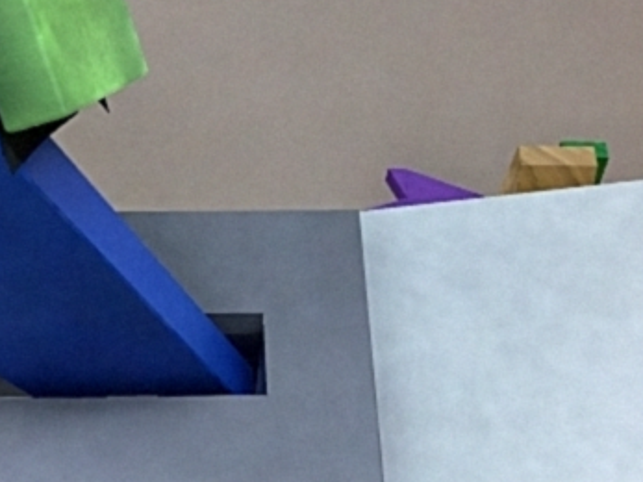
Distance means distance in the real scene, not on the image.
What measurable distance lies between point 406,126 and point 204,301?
0.23m

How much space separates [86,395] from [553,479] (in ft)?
0.23

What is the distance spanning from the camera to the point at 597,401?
0.611 ft

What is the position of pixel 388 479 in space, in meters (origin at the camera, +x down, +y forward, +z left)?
(0.034, 0.177, -0.009)

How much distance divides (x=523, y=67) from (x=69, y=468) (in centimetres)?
28.7

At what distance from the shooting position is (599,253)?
0.656ft

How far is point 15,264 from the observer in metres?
0.13

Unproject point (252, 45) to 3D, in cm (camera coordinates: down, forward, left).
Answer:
(-6.2, 40.0, 2.2)

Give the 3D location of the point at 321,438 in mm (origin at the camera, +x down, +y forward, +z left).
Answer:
(24, 153, 0)

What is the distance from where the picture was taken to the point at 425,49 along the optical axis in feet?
1.33

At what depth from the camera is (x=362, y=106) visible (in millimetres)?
391

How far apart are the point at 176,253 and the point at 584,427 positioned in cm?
6.6

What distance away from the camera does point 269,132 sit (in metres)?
0.38

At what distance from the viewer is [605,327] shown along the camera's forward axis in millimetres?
193

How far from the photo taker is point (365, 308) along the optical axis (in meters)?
0.16

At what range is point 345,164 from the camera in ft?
1.24
